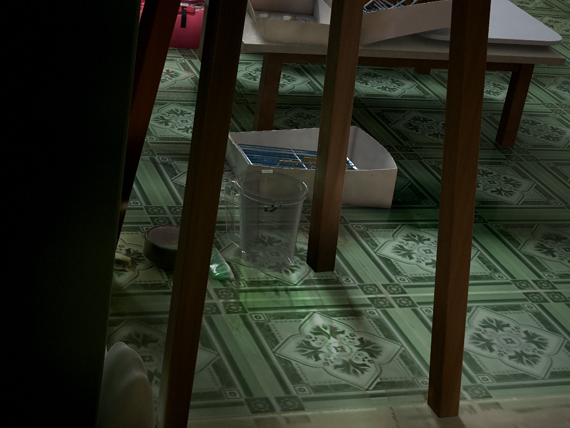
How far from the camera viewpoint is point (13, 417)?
1.48 meters

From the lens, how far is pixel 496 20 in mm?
2921

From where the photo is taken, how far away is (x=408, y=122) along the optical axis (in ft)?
9.78

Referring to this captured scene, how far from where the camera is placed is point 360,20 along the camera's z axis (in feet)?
6.46

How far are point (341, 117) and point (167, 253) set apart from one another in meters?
0.38

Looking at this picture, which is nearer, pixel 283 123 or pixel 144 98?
pixel 144 98

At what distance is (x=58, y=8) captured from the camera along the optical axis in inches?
49.62

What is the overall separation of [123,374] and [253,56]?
1800mm

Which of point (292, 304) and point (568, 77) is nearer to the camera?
point (292, 304)

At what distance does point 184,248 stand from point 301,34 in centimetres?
116.3

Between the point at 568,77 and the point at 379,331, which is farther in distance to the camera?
the point at 568,77

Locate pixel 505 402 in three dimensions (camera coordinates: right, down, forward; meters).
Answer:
(0.348, 0.297, 1.876)

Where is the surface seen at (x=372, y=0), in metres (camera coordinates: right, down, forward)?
(0.202, -0.492, 2.737)

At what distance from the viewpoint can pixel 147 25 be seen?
1.84 metres

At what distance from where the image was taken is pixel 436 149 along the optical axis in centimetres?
284.6

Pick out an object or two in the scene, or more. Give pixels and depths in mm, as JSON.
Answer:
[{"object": "clear plastic container", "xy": [271, 191], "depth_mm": 2192}]

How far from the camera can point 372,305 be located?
2.09m

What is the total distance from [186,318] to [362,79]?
1778 millimetres
